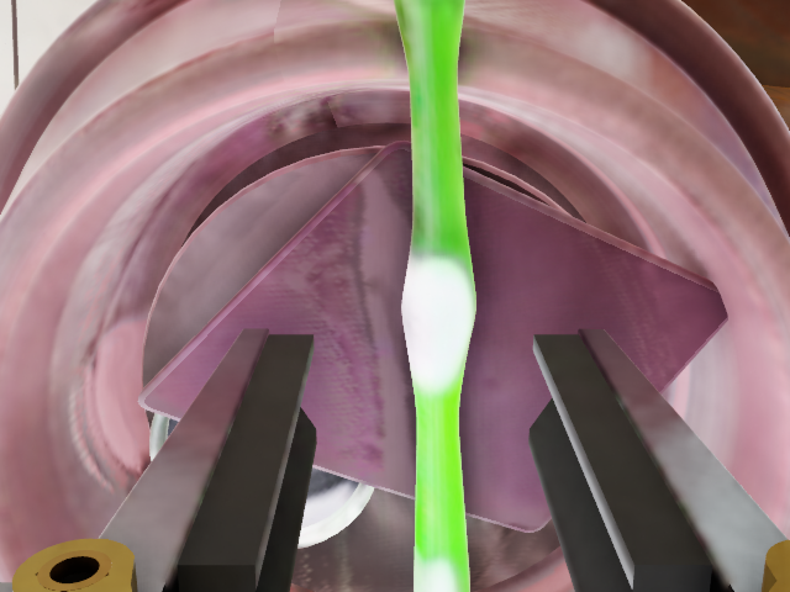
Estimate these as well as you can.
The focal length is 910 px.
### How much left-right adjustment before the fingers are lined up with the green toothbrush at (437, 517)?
Right: 0.4 centimetres

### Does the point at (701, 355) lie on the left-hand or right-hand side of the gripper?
Right

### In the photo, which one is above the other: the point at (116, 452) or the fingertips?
The fingertips

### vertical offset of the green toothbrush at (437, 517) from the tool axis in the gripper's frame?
Down: 3.4 centimetres

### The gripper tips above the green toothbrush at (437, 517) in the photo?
Yes

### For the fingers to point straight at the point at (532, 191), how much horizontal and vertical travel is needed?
Right: 2.3 centimetres / up: 2.6 centimetres

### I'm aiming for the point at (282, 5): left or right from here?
Left

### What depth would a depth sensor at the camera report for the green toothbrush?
18.1 centimetres

